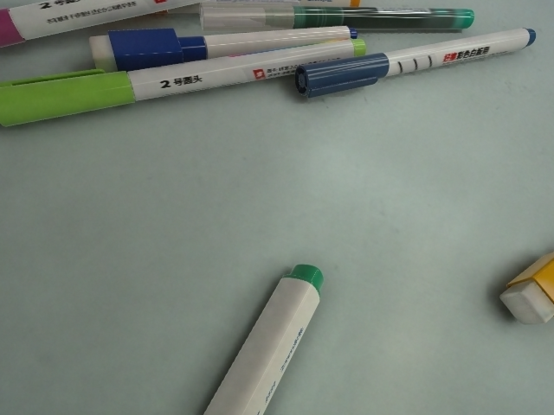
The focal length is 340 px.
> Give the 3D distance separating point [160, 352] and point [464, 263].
0.104 m.
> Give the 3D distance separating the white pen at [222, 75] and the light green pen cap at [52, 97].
0.056 m.
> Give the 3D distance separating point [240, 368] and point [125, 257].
0.046 m.
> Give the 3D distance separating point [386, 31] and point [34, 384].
0.198 m.
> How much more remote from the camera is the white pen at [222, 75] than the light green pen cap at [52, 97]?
0.020 m.
